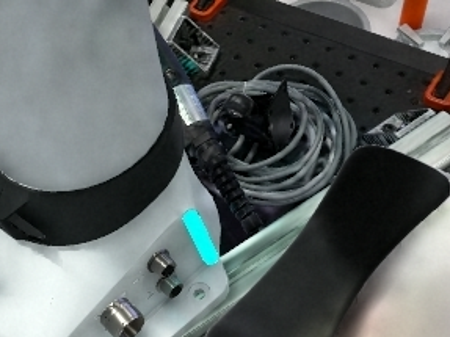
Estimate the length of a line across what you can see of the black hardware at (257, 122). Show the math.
Real span ≈ 6.2 cm
Edges: (224, 132), (291, 113)
Apparent span = sqrt((291 - 224)^2 + (132 - 113)^2) = 70 px
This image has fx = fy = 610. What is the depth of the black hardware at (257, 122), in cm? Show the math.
Depth = focal length * real span / apparent span = 610 * 6.2 / 70 = 54.0 cm
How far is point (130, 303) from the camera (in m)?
0.384
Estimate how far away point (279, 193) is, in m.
0.507
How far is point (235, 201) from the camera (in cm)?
48.4
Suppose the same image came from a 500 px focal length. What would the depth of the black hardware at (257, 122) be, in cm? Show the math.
Depth = focal length * real span / apparent span = 500 * 6.2 / 70 = 44.3 cm
